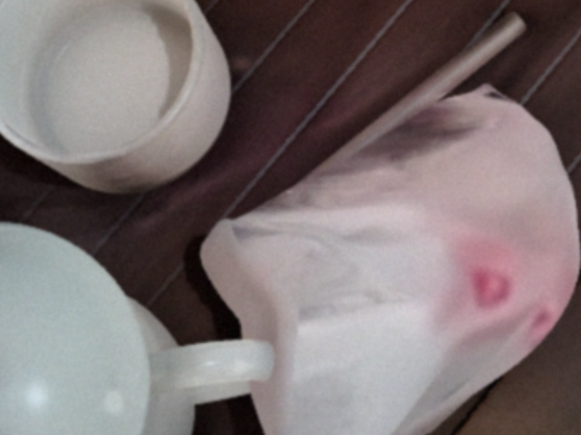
Say the depth of the white tea cup at (46, 69). Report lengths in inches. Leave out the unit.
18.8
Which is the far one, point (238, 24) or the white pink plastic bag at (428, 324)?
point (238, 24)
What is the depth value of point (286, 101)? Report lengths in inches. Leave out the unit.
18.4
how far apart the white pink plastic bag at (428, 324) and point (96, 249)
Report lengths in inches. Leave out the unit.
6.1
Along the optical axis, what's the offset from point (383, 371) to point (241, 406)? Report lengths in inches. Leave out the unit.
3.5
Depth to point (96, 249), please. Report lengths in inches. Leave out the unit.
18.4
Can you tell how far point (310, 159) is from the camera? Report lengths in inches. Leave out the unit.
18.2
What distance separates point (563, 57) from the camera? Report lengths in inches. Leave out the unit.
17.9
